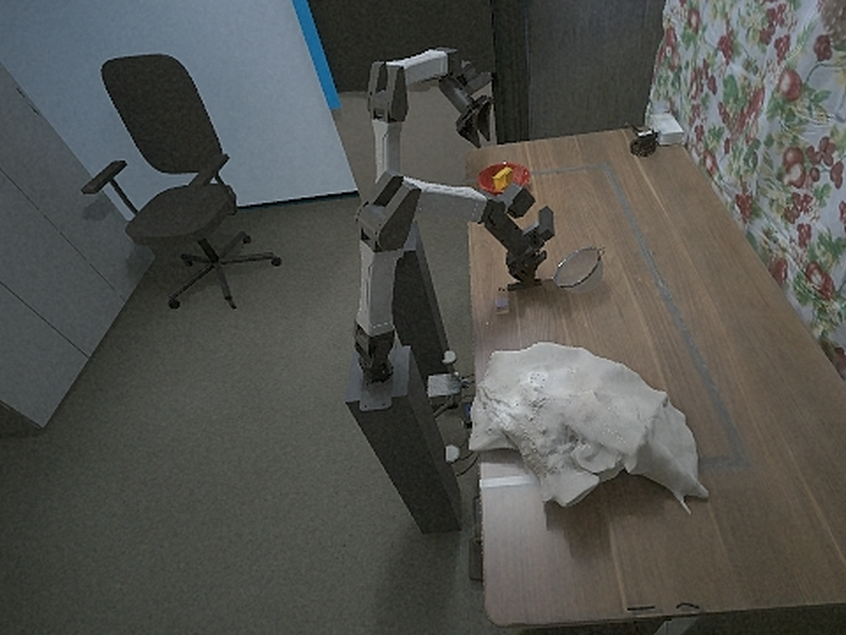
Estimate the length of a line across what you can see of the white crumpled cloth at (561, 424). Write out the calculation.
Actual span ≈ 41.2 cm
Edge pixels: (472, 420), (692, 432)
Span in the image = √((692 - 472)² + (432 - 420)²) = 220 px
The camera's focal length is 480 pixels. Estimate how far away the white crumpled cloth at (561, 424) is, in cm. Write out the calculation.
Distance = focal length × actual span / span in the image = 480 × 41.2 / 220 = 89.9 cm
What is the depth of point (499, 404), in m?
0.904
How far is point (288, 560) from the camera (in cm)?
169.0
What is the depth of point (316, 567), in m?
1.663
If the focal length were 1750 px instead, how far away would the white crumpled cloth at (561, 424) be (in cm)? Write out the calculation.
Distance = focal length × actual span / span in the image = 1750 × 41.2 / 220 = 327.7 cm
